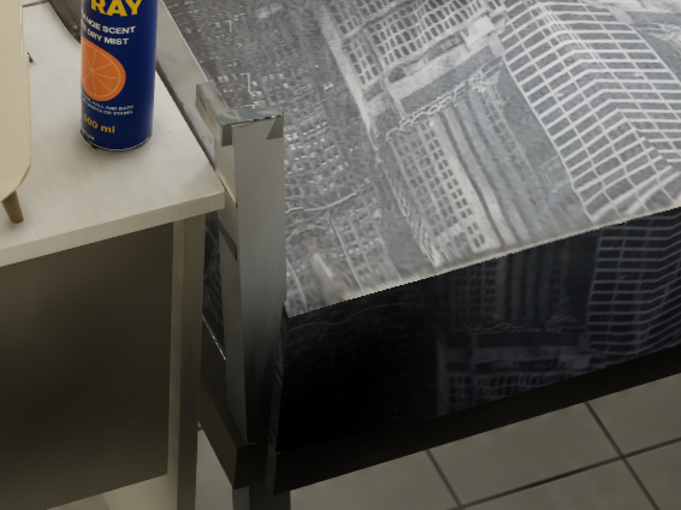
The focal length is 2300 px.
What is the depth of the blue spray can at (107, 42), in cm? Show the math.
Actual size ≈ 5.7 cm
Edge pixels: (80, 42), (156, 44)
Size in pixels = √((156 − 80)² + (44 − 42)²) = 76 px
Distance = focal length × actual size ÷ size in pixels = 2300 × 5.7 ÷ 76 = 172.5 cm
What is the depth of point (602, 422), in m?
2.621
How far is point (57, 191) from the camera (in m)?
1.762
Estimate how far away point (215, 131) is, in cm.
172.2
